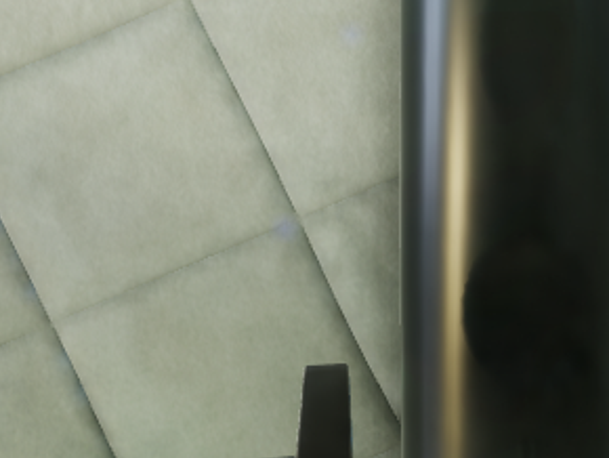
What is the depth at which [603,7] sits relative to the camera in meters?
0.17

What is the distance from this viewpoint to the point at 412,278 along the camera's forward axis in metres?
0.19

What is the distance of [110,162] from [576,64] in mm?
92

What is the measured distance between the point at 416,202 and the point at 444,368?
0.101 ft

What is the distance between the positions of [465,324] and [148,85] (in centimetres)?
7.8

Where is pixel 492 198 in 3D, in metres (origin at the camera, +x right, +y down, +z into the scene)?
(0.033, -0.005, 0.175)

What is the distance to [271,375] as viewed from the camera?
0.20 metres

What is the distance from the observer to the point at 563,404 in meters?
0.18

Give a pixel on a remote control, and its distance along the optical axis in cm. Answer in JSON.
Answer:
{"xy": [479, 456], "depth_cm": 18.2}

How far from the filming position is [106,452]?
8.22 inches

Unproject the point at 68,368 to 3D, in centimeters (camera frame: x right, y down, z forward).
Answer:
(-4.8, 2.9, 20.8)

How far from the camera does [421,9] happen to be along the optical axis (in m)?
0.18

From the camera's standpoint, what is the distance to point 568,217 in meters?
0.17

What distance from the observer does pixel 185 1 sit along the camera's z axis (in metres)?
0.20
